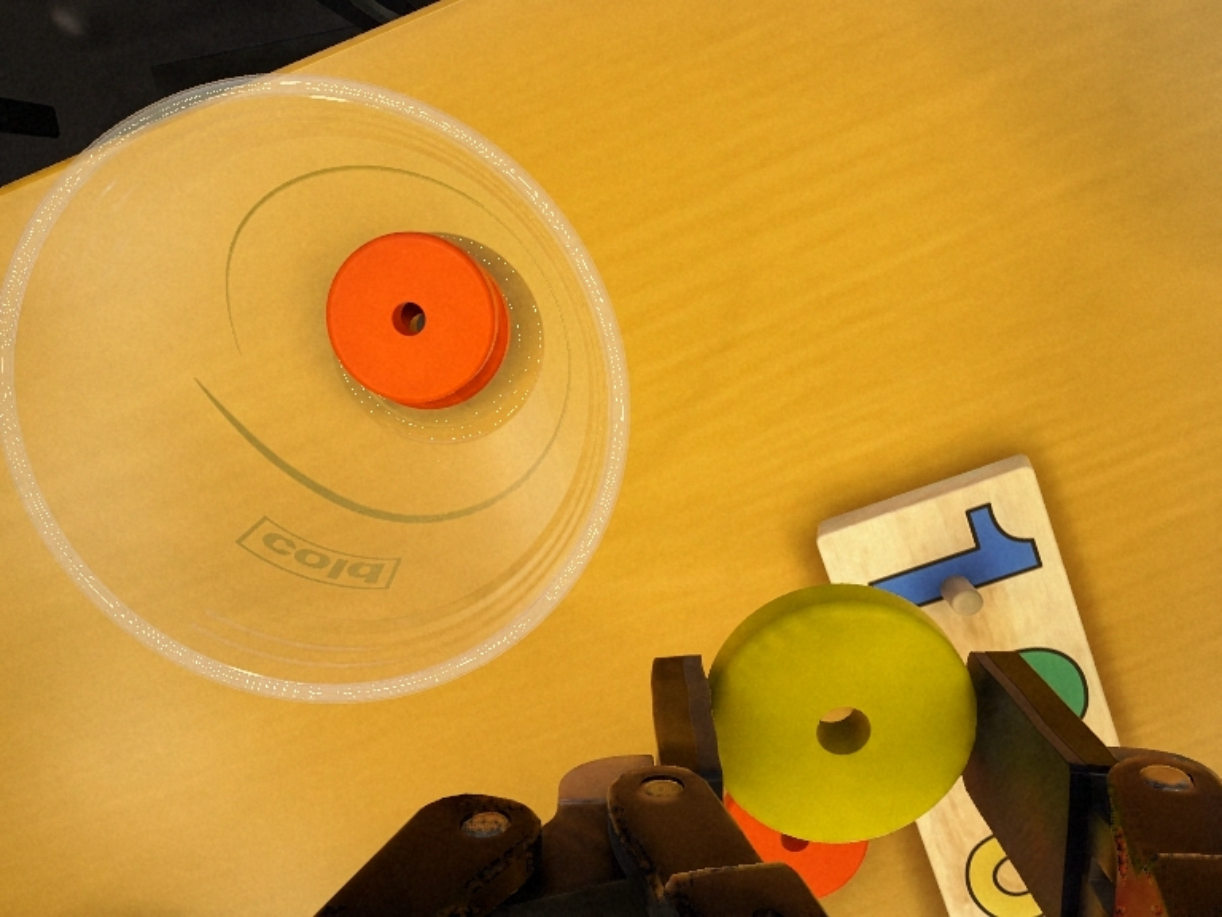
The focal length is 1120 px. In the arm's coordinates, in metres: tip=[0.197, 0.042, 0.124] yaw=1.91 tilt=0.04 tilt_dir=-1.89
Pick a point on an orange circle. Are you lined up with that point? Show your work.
Orange circle: at (379, 328)
Where the gripper would land: (756, 515)
Gap right in the picture ≈ -0.086 m
Gap up in the picture ≈ 0.051 m
Picture right, in the arm's axes = (cos(yaw), sin(yaw)) = (cos(1.91), sin(1.91)) = (-0.333, 0.943)
Picture up, in the arm's axes = (-sin(yaw), cos(yaw)) = (-0.943, -0.333)
Move = gap right × picture right + gap up × picture up = -0.086 × (-0.333, 0.943) + 0.051 × (-0.943, -0.333) = (-0.019, -0.098) m
Goal = tip + move = (0.197, 0.042) + (-0.019, -0.098) = (0.178, -0.056) m
Distance to move = √((-0.019)² + (-0.098)²) = 0.100 m
Lined up (within 0.02 m)? 0.100 ≥ 0.02, so no
